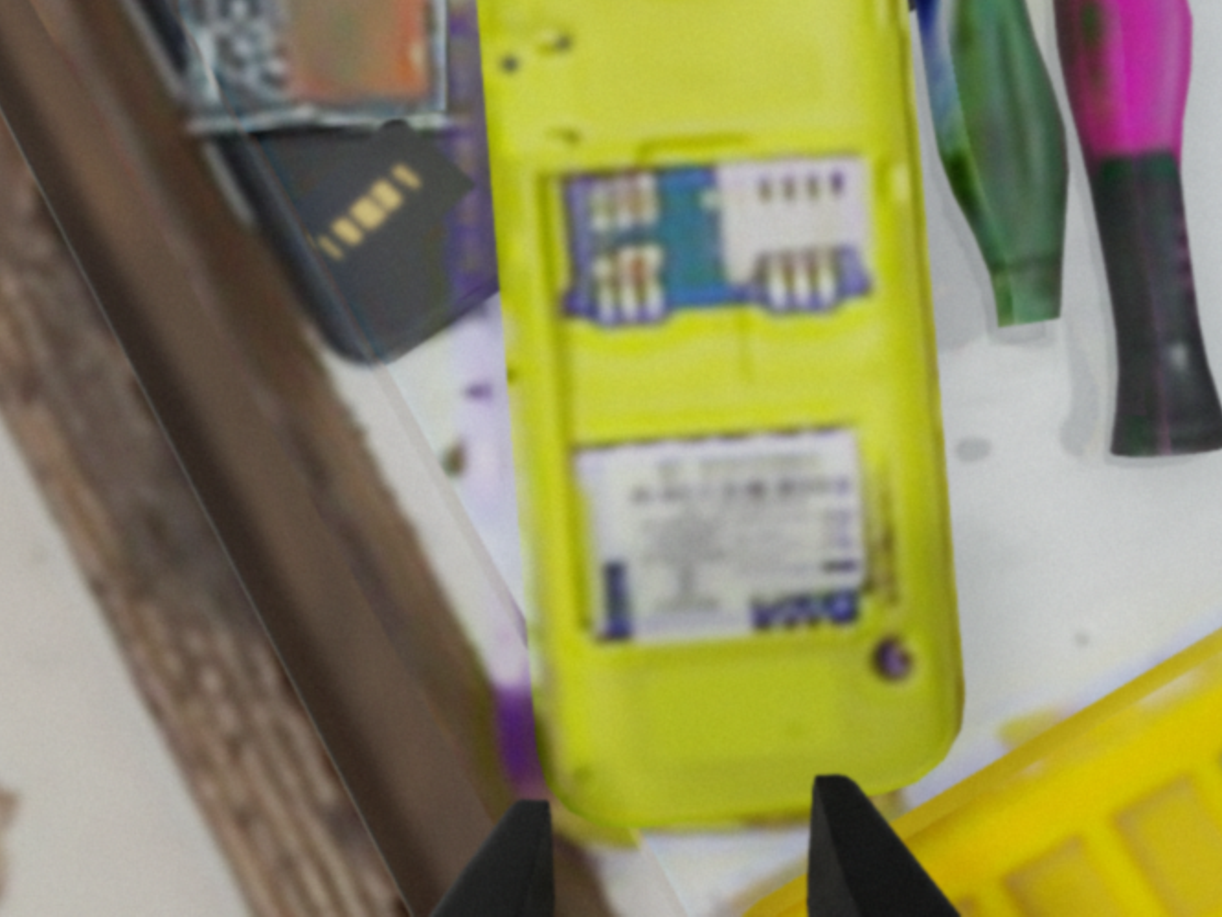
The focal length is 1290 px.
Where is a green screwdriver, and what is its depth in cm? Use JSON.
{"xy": [1006, 127], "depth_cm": 13.9}
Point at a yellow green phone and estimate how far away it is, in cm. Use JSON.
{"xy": [765, 293], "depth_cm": 14.1}
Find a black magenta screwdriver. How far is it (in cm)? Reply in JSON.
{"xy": [1129, 59], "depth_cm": 14.0}
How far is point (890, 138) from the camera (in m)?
0.141
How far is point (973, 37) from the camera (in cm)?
14.0
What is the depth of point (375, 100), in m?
0.153
